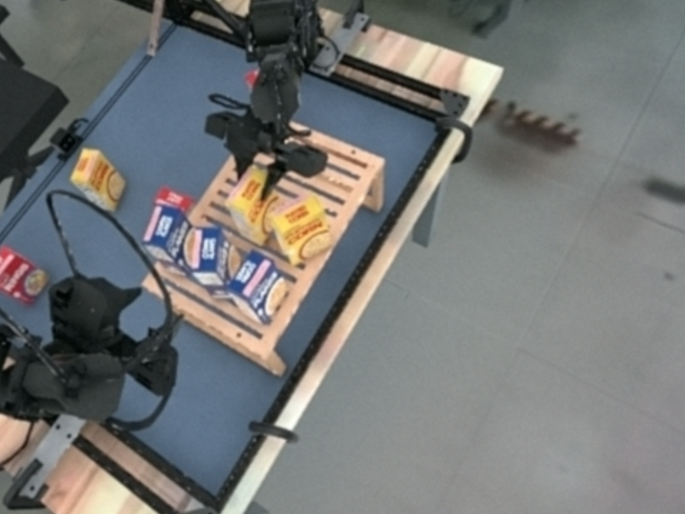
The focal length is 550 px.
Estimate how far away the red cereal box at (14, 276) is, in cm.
104.5
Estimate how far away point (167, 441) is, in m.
1.004
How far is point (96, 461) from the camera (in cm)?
99.4
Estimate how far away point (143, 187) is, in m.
1.232
